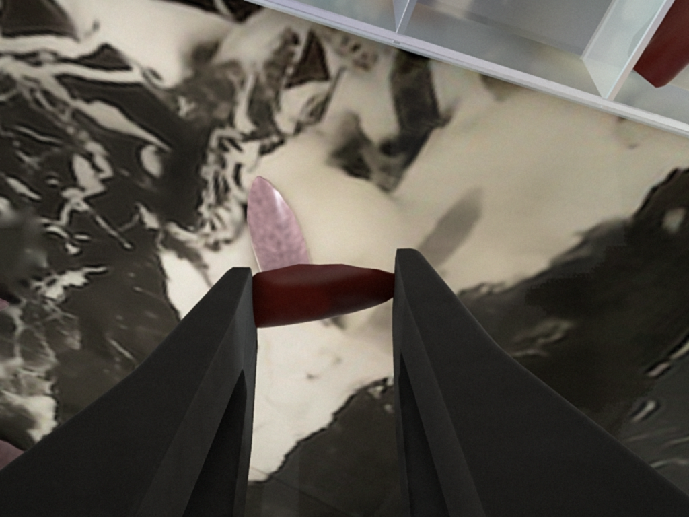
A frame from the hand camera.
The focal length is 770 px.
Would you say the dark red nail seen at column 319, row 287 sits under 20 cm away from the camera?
Yes

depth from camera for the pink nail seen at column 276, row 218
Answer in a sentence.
In camera coordinates, the pink nail seen at column 276, row 218 has a depth of 14.5 cm.

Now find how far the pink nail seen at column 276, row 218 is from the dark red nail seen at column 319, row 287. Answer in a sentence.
Measured in 3D, the distance from the dark red nail seen at column 319, row 287 to the pink nail seen at column 276, row 218 is 4.0 cm.

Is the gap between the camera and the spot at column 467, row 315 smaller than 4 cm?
No

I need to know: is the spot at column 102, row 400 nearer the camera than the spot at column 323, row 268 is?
Yes

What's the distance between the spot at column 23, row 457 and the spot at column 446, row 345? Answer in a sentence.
The real-world distance between the spot at column 23, row 457 and the spot at column 446, row 345 is approximately 3.9 cm.

